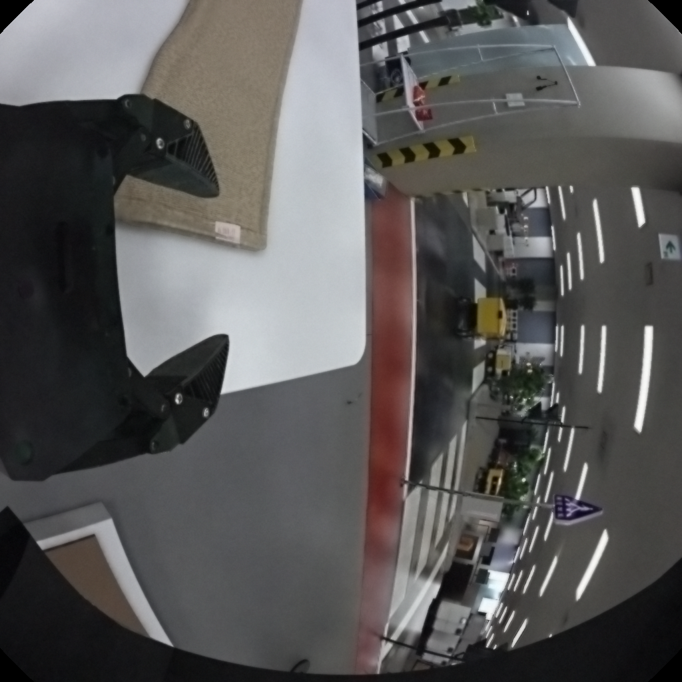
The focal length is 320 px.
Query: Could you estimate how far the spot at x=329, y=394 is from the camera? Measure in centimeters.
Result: Roughly 179.5 centimeters.
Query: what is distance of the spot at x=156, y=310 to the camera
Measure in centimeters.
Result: That's 21.6 centimeters.
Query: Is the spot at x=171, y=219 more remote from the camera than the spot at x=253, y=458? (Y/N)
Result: N
